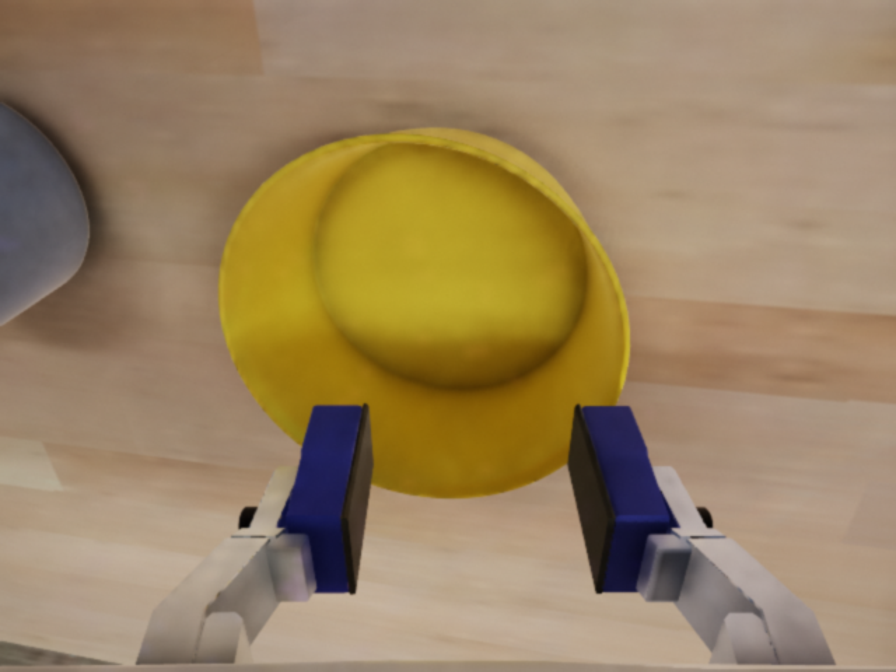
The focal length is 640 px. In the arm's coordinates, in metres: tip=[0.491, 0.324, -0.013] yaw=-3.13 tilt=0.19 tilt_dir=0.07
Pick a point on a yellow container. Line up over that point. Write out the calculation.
Yellow container: pixel (457, 233)
Where the gripper would land: (511, 272)
Offset right in the picture ≈ -0.019 m
Offset up in the picture ≈ 0.013 m
Picture right, in the arm's axes = (cos(yaw), sin(yaw)) = (cos(-3.13), sin(-3.13)) = (-1.000, -0.012)
Picture up, in the arm's axes = (-sin(yaw), cos(yaw)) = (0.012, -1.000)
Move = offset right * picture right + offset up * picture up = -0.019 * (-1.000, -0.012) + 0.013 * (0.012, -1.000) = (0.019, -0.013) m
Target = tip + move = (0.491, 0.324) + (0.019, -0.013) = (0.510, 0.311) m
Length of the move = sqrt(0.019^2 + (-0.013)^2) = 0.023 m
Lined up before moving (within 0.02 m)? 0.023 >= 0.02, so no
